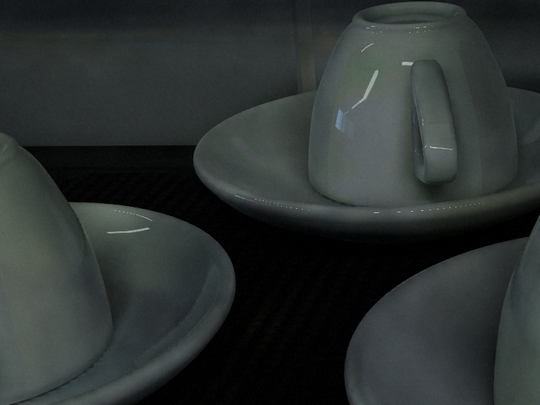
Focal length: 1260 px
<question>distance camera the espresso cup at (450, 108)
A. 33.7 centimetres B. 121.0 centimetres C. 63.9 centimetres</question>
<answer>A</answer>
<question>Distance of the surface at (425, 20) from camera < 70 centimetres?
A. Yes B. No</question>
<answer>A</answer>
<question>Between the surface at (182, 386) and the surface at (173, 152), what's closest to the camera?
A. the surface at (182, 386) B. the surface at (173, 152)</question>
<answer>A</answer>
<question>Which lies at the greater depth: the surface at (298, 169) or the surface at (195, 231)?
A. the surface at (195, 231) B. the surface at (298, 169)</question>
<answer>B</answer>
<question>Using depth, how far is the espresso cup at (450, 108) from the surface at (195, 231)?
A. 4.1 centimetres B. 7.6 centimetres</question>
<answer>B</answer>
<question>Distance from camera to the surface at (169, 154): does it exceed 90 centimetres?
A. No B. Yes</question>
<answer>A</answer>
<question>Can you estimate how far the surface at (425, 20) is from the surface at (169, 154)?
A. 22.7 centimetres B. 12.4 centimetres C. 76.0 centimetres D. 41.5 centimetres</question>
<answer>B</answer>
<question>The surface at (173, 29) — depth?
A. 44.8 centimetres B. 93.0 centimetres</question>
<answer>A</answer>
